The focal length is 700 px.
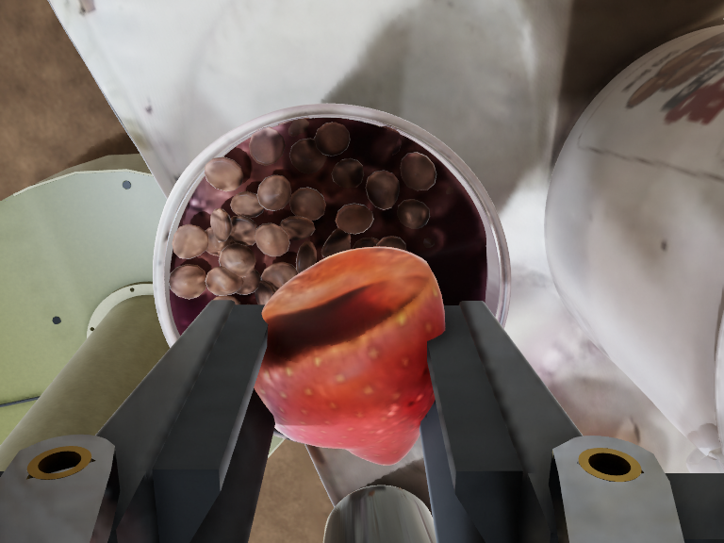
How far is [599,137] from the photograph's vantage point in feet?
0.921

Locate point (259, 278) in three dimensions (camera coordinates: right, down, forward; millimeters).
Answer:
(-26, 2, 180)

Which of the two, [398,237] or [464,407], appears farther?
[398,237]

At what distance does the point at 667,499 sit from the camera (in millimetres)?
64

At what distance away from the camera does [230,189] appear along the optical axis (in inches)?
6.75

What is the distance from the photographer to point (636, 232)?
0.229m

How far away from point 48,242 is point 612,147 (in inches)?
36.55

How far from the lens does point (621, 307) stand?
0.799 feet

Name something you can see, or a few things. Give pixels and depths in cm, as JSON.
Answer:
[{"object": "red strawberry", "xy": [348, 394], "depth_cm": 11.3}]

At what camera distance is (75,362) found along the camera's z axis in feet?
2.715

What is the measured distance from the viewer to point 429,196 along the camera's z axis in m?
0.177

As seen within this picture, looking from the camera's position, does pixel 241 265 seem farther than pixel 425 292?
Yes

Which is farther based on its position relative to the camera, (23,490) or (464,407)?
(464,407)

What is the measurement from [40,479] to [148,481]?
0.043ft

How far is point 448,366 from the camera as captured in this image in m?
0.105

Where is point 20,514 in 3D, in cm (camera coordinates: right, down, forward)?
(-3.1, 2.2, 6.3)

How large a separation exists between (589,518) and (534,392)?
0.033 metres

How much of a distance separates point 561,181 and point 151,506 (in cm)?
25.9
